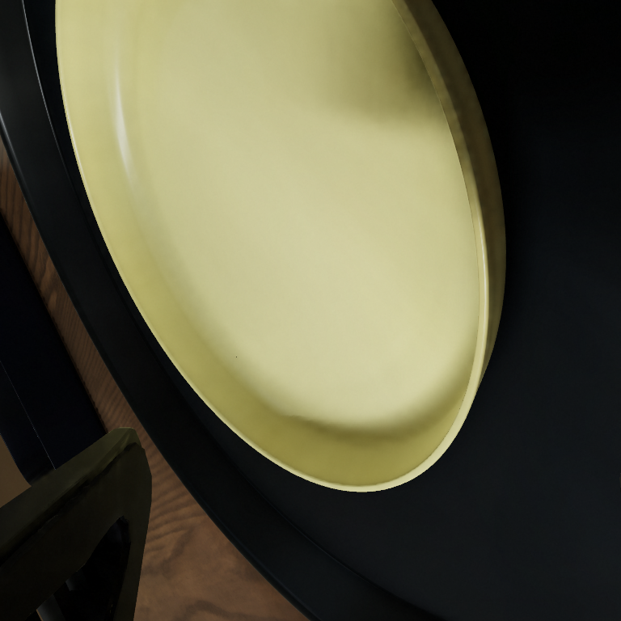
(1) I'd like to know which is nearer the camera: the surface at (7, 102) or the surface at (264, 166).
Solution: the surface at (264, 166)
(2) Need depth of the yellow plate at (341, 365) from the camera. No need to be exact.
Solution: 21 centimetres
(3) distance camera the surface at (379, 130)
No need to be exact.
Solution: 15 centimetres
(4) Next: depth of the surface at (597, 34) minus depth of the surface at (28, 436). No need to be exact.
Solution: -51 centimetres
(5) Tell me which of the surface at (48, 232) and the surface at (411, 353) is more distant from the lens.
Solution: the surface at (48, 232)
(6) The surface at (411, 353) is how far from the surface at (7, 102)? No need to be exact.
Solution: 24 centimetres
